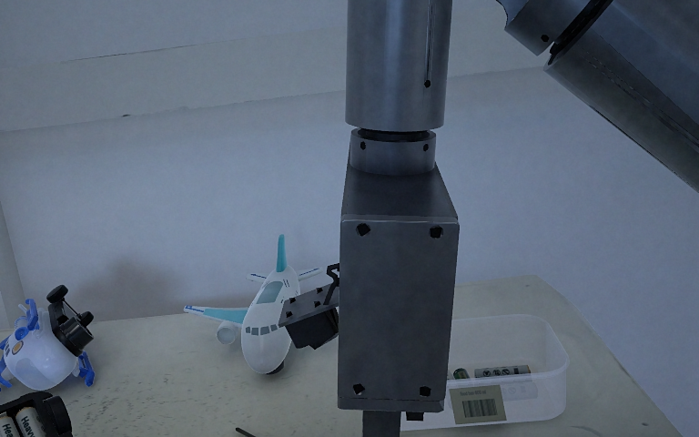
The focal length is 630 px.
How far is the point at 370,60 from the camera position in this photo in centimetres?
27.1

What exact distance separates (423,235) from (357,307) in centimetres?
3.8

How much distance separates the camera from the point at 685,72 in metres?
0.27

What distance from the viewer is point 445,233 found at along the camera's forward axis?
0.23m

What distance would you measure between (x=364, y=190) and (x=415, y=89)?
5.0 centimetres

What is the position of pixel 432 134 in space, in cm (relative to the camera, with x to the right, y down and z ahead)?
(4.0, -4.0, 30.1)

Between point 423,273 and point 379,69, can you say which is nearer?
point 423,273

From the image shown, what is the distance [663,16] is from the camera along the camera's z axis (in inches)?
10.63

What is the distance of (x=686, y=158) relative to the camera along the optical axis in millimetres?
293

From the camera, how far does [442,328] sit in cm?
24.3

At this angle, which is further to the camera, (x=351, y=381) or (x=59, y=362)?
(x=59, y=362)

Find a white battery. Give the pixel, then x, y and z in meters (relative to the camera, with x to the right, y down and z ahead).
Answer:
(35, 426), at (-0.232, 0.154, 0.466)

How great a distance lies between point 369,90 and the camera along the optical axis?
0.904 feet

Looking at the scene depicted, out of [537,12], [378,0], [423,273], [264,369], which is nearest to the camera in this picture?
[423,273]

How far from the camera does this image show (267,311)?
0.64m

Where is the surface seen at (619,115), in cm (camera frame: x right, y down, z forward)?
(12.7, -4.9, 29.8)

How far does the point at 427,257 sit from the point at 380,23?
0.10 m
